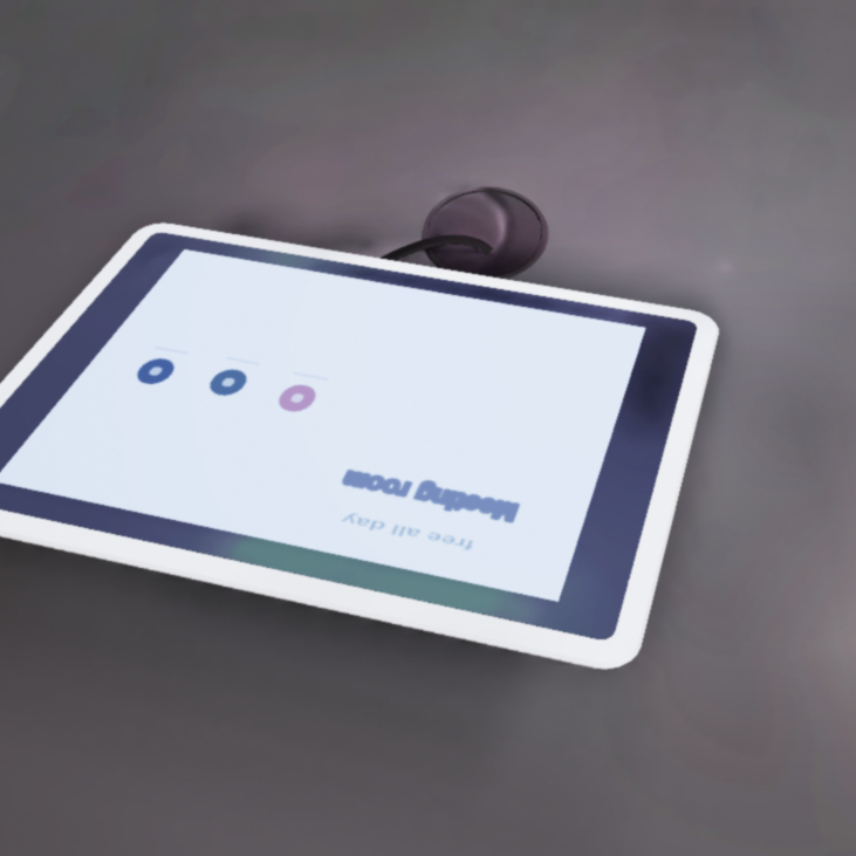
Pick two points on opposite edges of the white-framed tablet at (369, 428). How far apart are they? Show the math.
Real span ≈ 26.6 cm
Edges: (28, 353), (677, 497)
Apparent span = √((677 − 28)² + (497 − 353)²) = 665 px
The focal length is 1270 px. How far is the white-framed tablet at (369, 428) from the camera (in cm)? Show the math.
Depth = focal length × real span ÷ apparent span = 1270 × 26.6 ÷ 665 = 50.8 cm
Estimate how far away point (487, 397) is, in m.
0.495
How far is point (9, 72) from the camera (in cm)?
67.1
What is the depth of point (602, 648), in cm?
40.5
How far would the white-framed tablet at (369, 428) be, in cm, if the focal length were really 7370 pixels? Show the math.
Depth = focal length × real span ÷ apparent span = 7370 × 26.6 ÷ 665 = 294.8 cm
